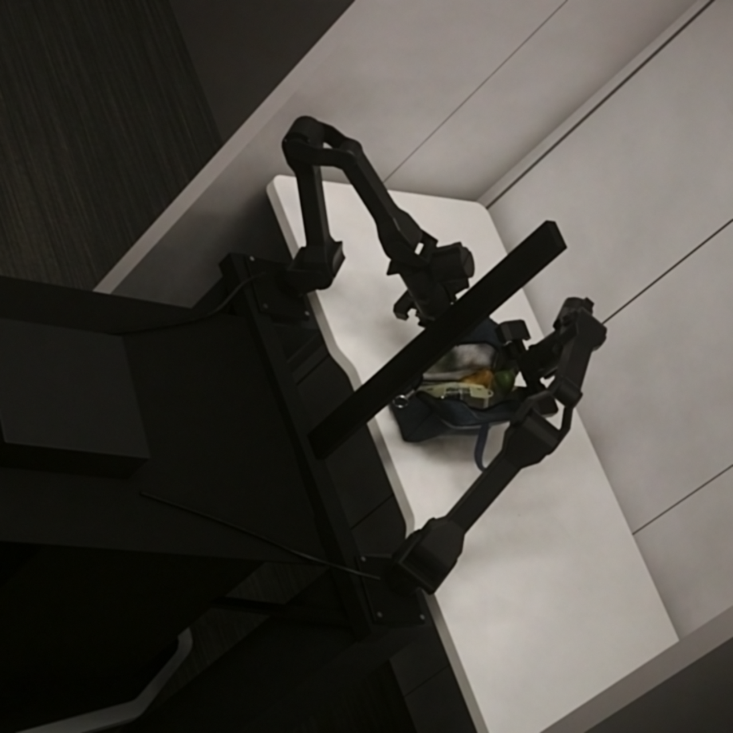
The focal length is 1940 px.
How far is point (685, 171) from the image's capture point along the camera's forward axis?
3753 millimetres

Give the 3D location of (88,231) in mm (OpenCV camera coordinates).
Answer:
(-641, -311, 4461)

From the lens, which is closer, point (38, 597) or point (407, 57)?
point (38, 597)

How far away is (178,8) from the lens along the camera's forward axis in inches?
201.43

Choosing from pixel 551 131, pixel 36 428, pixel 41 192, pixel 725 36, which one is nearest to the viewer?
pixel 36 428

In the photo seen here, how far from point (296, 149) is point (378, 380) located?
16.75 inches

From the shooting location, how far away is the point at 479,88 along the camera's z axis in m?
3.754

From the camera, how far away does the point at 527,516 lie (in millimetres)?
3621

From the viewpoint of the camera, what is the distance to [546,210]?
157.64 inches

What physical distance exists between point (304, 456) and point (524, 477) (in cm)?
55.2

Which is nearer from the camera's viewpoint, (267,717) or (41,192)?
(267,717)

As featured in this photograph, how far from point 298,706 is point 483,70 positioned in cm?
124.8

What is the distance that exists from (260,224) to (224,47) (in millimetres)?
1184

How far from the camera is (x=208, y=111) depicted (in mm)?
4990

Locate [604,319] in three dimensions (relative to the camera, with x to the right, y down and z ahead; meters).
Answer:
(0.477, -0.095, 3.879)

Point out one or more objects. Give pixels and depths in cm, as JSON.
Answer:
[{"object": "black cable", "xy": [311, 558], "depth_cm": 319.5}]

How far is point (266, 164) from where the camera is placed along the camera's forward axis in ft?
12.220

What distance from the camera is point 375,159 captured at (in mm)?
3851
